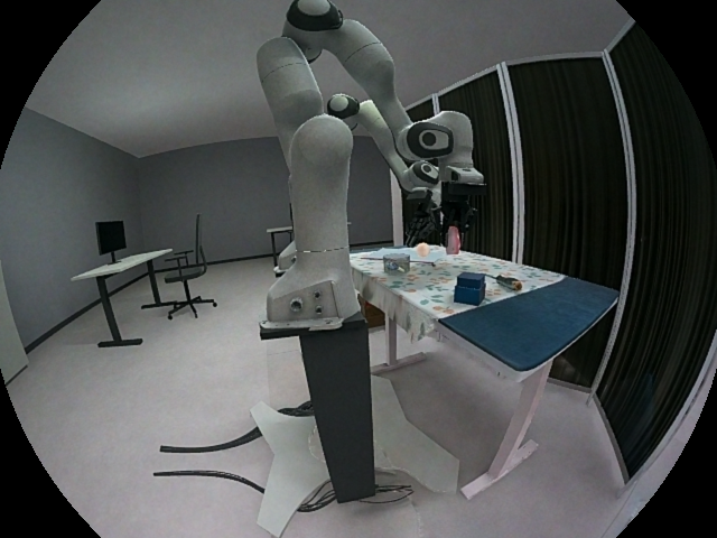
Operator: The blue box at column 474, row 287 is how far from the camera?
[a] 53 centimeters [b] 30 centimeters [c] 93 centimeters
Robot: [a]
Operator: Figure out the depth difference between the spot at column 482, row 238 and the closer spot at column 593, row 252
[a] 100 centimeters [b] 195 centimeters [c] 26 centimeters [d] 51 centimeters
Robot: [d]
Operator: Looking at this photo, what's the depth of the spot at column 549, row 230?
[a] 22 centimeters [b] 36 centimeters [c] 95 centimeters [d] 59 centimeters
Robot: [c]
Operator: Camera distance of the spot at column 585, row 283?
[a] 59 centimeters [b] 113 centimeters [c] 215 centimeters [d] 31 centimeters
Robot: [a]
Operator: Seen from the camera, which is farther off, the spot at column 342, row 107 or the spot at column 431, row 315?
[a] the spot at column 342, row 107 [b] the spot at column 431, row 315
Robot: [a]
